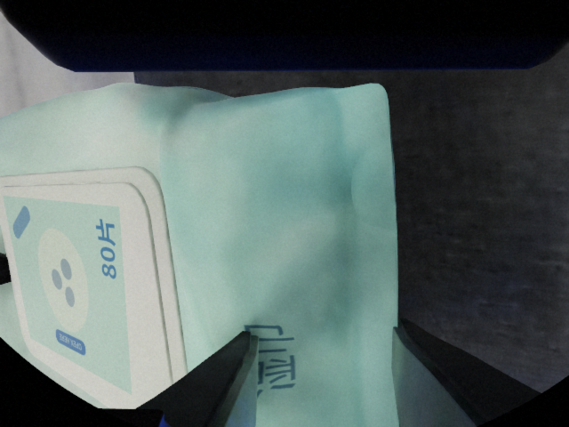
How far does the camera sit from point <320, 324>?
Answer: 123 mm or so.
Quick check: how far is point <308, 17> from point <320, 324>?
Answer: That's roughly 111 mm.
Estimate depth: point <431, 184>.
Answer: Close to 179 mm.
